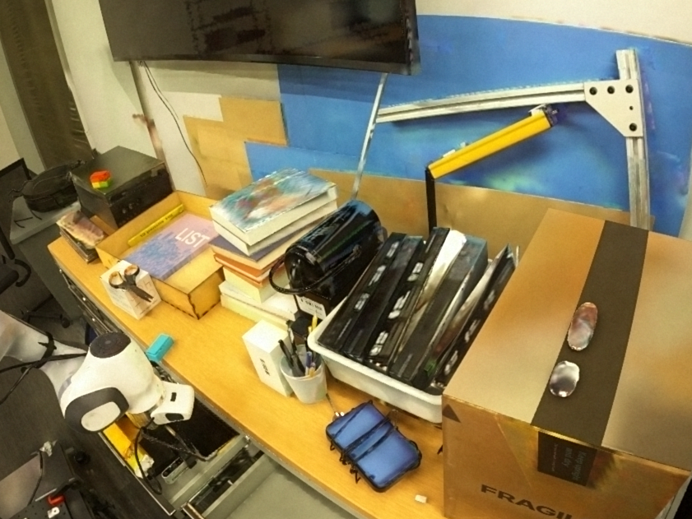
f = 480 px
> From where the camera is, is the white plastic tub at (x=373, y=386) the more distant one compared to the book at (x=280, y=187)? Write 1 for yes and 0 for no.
0
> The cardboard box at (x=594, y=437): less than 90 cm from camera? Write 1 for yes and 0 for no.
1
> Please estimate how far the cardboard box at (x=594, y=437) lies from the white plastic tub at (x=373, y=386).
roughly 42 cm
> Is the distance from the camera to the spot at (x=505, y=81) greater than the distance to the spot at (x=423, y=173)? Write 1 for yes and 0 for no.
0
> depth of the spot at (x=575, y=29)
roughly 82 cm
